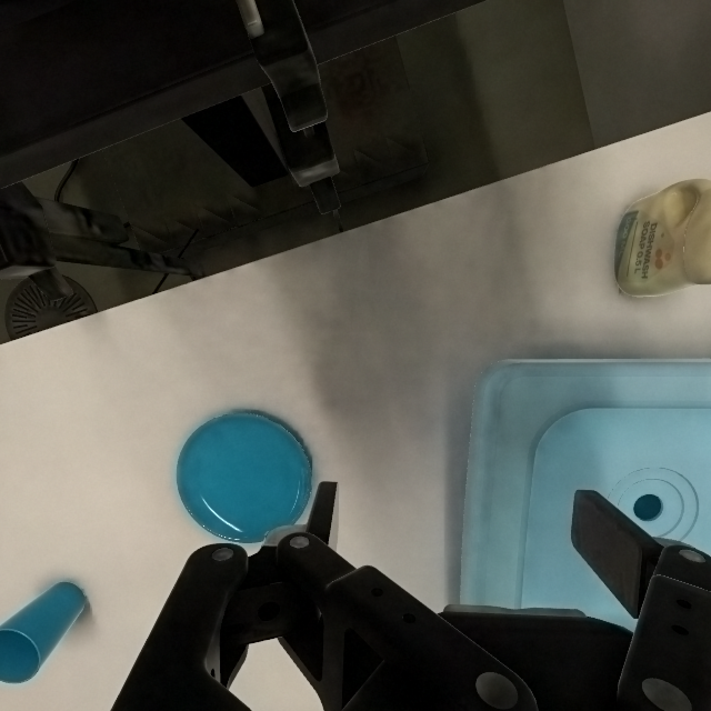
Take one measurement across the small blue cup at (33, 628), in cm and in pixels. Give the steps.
True size: about 3.6 cm
Edges: (13, 614), (56, 646)
Apparent size = sqrt((56 - 13)^2 + (646 - 614)^2) = 54 px
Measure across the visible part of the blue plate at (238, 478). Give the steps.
True size: about 9.8 cm
Edges: (185, 507), (301, 446)
Apparent size = sqrt((301 - 185)^2 + (507 - 446)^2) = 131 px
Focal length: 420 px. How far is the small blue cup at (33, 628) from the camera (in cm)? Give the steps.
Distance from the camera = focal length * true size / apparent size = 420 * 3.6 / 54 = 28.0 cm
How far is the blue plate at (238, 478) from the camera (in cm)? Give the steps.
Distance from the camera = focal length * true size / apparent size = 420 * 9.8 / 131 = 31.4 cm
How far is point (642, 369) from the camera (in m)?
0.195
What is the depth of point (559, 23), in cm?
85.2
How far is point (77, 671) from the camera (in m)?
0.340
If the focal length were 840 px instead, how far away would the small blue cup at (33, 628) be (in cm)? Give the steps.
Distance from the camera = focal length * true size / apparent size = 840 * 3.6 / 54 = 56.0 cm
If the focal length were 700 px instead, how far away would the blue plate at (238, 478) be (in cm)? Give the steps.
Distance from the camera = focal length * true size / apparent size = 700 * 9.8 / 131 = 52.4 cm
